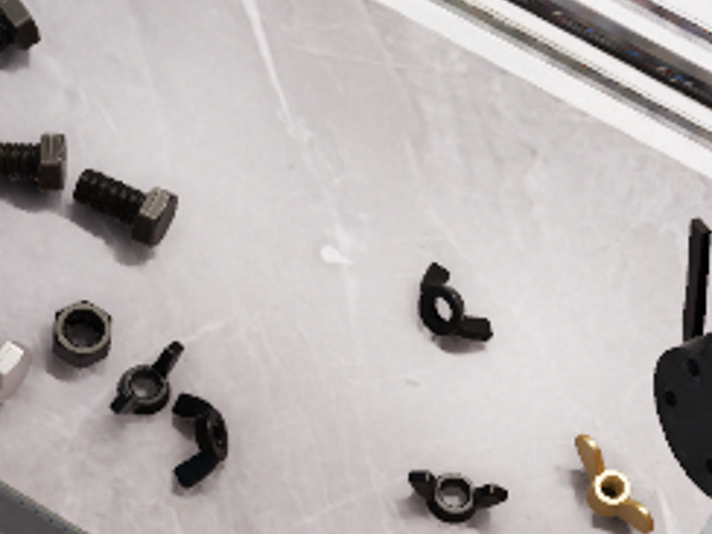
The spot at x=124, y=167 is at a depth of 1.48 metres.
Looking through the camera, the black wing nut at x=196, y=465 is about 1.42 metres away.
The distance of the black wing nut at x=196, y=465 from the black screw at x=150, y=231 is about 0.10 metres.
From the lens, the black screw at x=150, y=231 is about 1.45 metres away.
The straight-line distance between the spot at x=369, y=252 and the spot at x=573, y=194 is 0.10 metres.
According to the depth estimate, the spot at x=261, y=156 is 1.49 metres from the camera.
